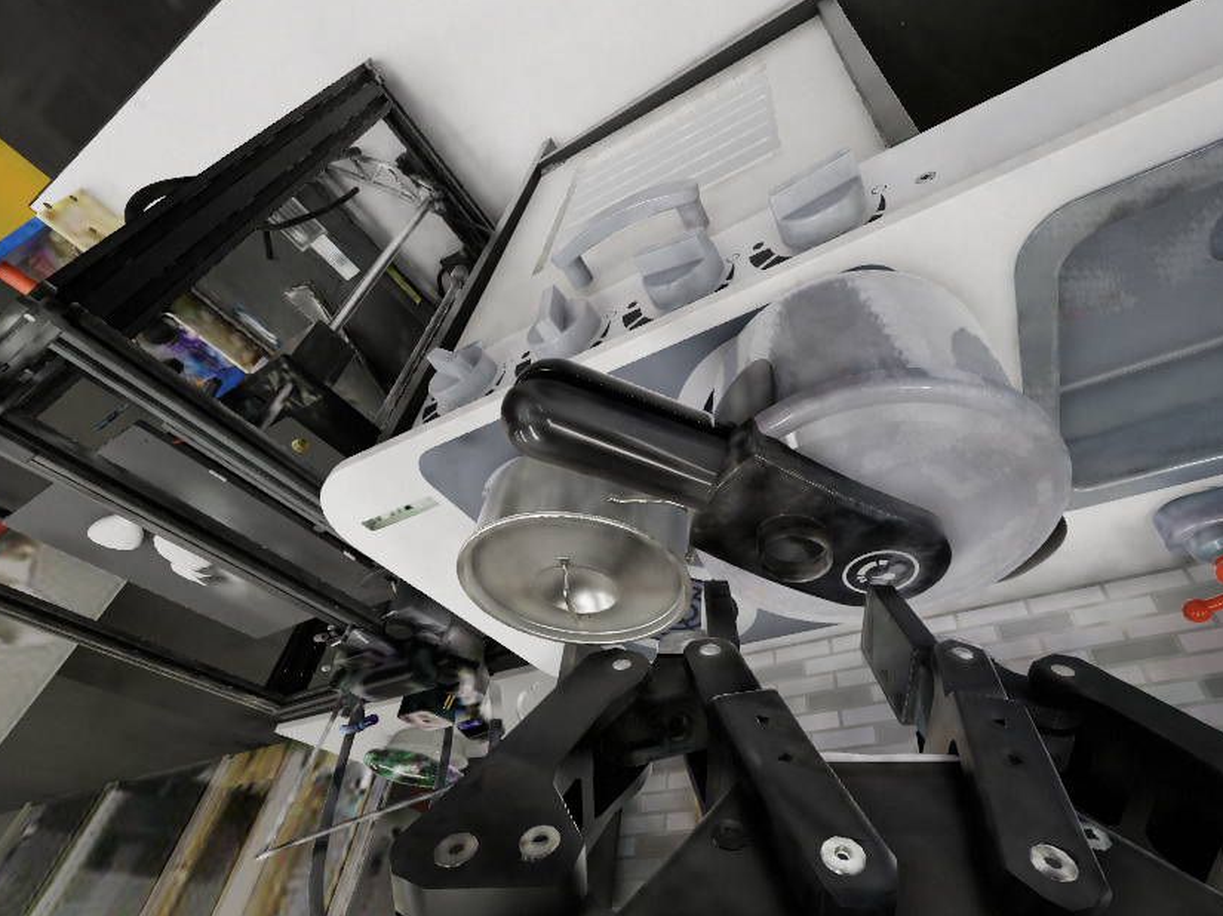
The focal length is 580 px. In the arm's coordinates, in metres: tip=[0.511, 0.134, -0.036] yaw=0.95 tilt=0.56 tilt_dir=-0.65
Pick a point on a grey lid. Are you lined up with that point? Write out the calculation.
Grey lid: at (848, 454)
Where the gripper would land: (786, 533)
Gap right in the image ≈ 0.016 m
Gap up in the image ≈ 0.026 m
Image right, in the arm's axes = (cos(yaw), sin(yaw)) = (cos(0.95), sin(0.95)) = (0.582, 0.813)
Image up, in the arm's axes = (-sin(yaw), cos(yaw)) = (-0.813, 0.582)
Move = gap right * image right + gap up * image up = 0.016 * (0.582, 0.813) + 0.026 * (-0.813, 0.582) = (-0.012, 0.028) m
New position = tip + move = (0.511, 0.134) + (-0.012, 0.028) = (0.499, 0.162) m
Length of the move = sqrt((-0.012)^2 + 0.028^2) = 0.030 m
Lined up (within 0.02 m)? 0.030 >= 0.02, so no
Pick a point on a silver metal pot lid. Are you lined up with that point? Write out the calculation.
Silver metal pot lid: at (645, 595)
Where the gripper would land: (786, 533)
Gap right in the image ≈ -0.055 m
Gap up in the image ≈ -0.114 m
Image right, in the arm's axes = (cos(yaw), sin(yaw)) = (cos(0.95), sin(0.95)) = (0.582, 0.813)
Image up, in the arm's axes = (-sin(yaw), cos(yaw)) = (-0.813, 0.582)
Move = gap right * image right + gap up * image up = -0.055 * (0.582, 0.813) + (-0.114) * (-0.813, 0.582) = (0.061, -0.111) m
New position = tip + move = (0.511, 0.134) + (0.061, -0.111) = (0.572, 0.023) m
Length of the move = sqrt(0.061^2 + (-0.111)^2) = 0.127 m
Lined up (within 0.02 m)? 0.127 >= 0.02, so no
